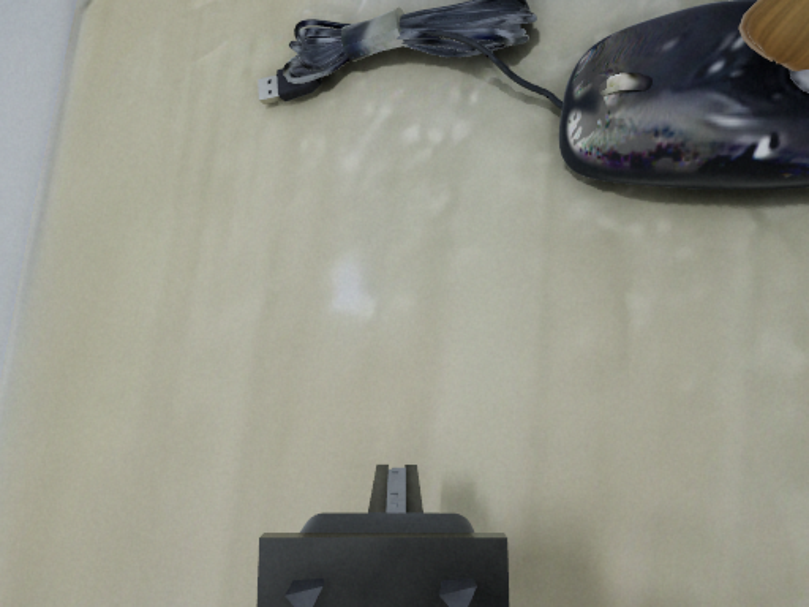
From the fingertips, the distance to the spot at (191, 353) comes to 15.4 cm.
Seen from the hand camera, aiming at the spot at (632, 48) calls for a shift up.
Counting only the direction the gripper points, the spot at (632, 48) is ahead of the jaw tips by 7.4 cm.
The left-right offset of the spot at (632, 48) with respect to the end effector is 8.6 cm to the right.
